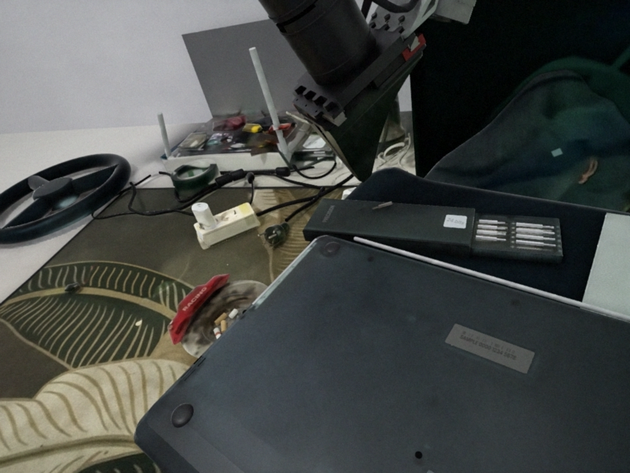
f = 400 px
Q: What's the z-distance of the black power plug at pixel (277, 234) from the camera, in inches? Answer in JSON.
A: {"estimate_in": 28.4}
Q: Can you measure the black power plug at pixel (277, 234) to the white power strip at pixel (227, 228), in inches? Answer in JSON.
A: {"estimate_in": 4.6}
Q: Determine the additional camera distance of the black steering wheel at pixel (55, 190) over the white power strip at pixel (227, 228). Give it in inches. Answer in JSON.
A: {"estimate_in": 10.8}
Q: Distance of the dark green tape roll at pixel (193, 174) from the lens, in inches? Answer in JSON.
A: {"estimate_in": 40.6}
Q: The spot at pixel (370, 258) — depth, in inches? Answer in JSON.
A: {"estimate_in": 13.0}
